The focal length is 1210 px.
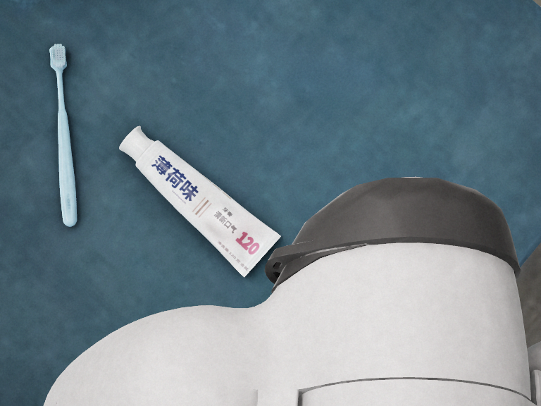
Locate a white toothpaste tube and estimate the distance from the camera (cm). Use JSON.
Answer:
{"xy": [190, 191], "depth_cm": 119.2}

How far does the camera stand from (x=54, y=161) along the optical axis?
1217 millimetres

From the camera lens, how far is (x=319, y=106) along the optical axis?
1.248 meters

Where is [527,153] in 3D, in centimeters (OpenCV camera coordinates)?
(26.6, -5.1, 125.3)

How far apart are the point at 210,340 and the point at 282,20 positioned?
755 millimetres

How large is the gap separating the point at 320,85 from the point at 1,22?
0.335 m

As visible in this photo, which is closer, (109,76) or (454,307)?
(454,307)

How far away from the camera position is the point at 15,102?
48.31 inches

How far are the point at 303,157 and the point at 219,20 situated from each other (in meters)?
0.170

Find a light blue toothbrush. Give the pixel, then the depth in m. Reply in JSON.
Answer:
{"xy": [70, 185], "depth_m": 1.204}

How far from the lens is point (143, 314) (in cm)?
119.1

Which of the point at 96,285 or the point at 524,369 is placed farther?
the point at 96,285

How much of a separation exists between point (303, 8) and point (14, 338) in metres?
0.449

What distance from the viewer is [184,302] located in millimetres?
1196

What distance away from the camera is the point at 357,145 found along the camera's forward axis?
1242 mm

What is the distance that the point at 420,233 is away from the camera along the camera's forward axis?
1.784ft

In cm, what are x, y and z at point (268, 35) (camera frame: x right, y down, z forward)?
(-0.3, -17.4, 126.1)

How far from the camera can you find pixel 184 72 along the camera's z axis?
1246mm

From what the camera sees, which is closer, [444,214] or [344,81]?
[444,214]
